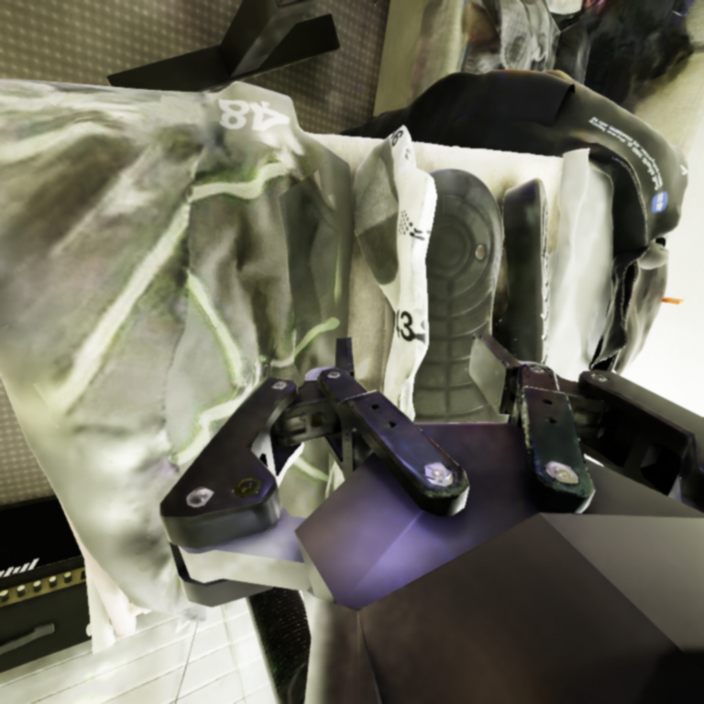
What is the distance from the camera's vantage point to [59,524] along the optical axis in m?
1.030

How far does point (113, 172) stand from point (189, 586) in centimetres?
17.5

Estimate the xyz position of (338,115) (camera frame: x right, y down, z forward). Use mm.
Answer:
(-47, -838, 1202)

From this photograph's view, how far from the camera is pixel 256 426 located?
92mm

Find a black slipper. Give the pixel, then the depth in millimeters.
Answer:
(533, 303), 300 millimeters

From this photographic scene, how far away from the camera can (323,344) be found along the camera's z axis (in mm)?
263

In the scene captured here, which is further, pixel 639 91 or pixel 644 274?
pixel 639 91

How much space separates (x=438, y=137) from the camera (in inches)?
21.54

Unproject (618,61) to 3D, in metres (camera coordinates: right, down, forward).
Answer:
(0.733, -0.799, 0.936)

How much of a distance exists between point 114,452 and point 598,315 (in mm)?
551

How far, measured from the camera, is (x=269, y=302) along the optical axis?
220 millimetres

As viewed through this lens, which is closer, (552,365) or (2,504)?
(552,365)

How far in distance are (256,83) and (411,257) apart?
1.205 meters

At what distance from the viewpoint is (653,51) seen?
927 millimetres

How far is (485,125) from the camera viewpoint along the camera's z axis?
1.563 feet

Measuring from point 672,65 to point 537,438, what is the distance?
1.449 m

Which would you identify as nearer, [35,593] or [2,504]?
[35,593]

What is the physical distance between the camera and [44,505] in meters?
1.086
